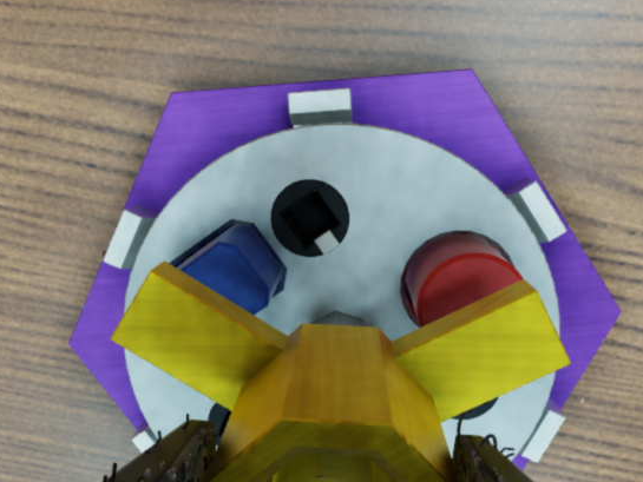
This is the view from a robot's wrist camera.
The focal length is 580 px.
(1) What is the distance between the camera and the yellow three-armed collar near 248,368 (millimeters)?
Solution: 110
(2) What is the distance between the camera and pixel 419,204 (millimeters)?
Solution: 146
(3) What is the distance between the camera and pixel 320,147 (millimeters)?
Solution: 144
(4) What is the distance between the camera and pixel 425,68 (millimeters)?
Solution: 170
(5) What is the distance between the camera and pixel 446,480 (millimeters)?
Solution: 80
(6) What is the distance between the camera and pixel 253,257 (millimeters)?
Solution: 139
